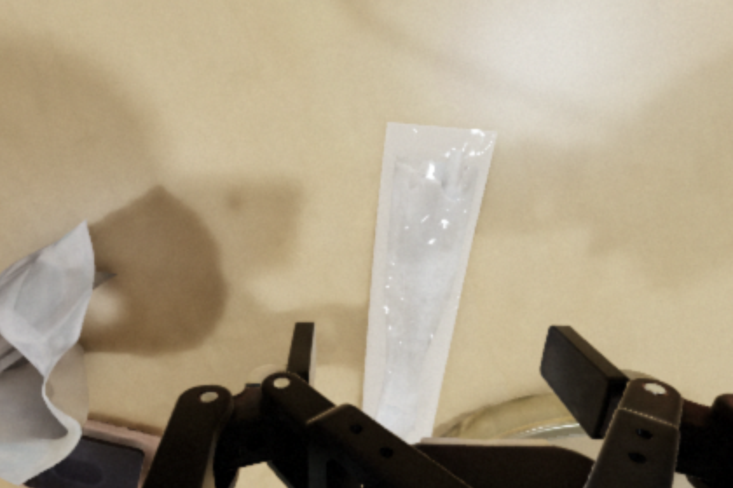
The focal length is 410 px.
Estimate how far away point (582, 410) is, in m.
0.131
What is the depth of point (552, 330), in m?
0.150
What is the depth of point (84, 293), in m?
0.176
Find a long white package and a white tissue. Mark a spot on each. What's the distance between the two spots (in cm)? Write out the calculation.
Long white package: at (402, 305), depth ≈ 21.8 cm
White tissue: at (16, 417), depth ≈ 18.7 cm
Gap in the image plane ≈ 18.7 cm
Depth gap = 21.8 − 18.7 = 3.1 cm
Distance = √(gap in the image plane² + depth gap²) = √(18.7² + 3.1²) = 19.0 cm
